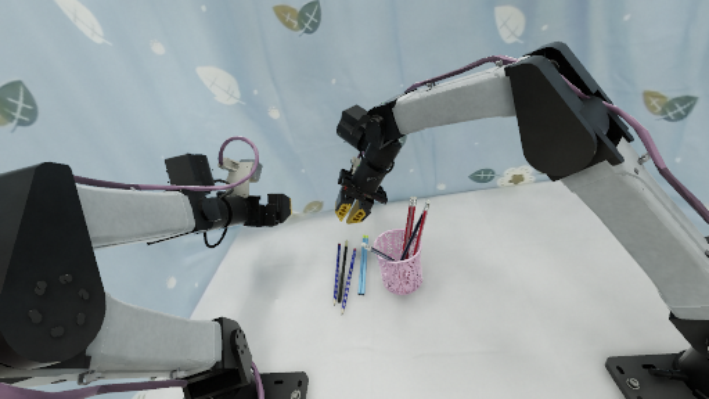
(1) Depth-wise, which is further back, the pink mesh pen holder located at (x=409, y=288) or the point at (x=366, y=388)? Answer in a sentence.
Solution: Depth comparison of the pink mesh pen holder located at (x=409, y=288) and the point at (x=366, y=388): the farther is the pink mesh pen holder located at (x=409, y=288).
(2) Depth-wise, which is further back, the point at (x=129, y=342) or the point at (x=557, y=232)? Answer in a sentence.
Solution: Depth comparison of the point at (x=129, y=342) and the point at (x=557, y=232): the farther is the point at (x=557, y=232).
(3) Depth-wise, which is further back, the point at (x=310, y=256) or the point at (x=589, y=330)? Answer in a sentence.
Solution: Depth comparison of the point at (x=310, y=256) and the point at (x=589, y=330): the farther is the point at (x=310, y=256).
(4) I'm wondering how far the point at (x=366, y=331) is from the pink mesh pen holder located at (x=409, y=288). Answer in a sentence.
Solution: From the pink mesh pen holder located at (x=409, y=288) to the point at (x=366, y=331) it is 109 mm.
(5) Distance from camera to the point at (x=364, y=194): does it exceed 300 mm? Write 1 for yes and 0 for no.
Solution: 1
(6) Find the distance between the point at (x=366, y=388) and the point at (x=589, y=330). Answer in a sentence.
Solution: As the crow flies, the point at (x=366, y=388) to the point at (x=589, y=330) is 347 mm.
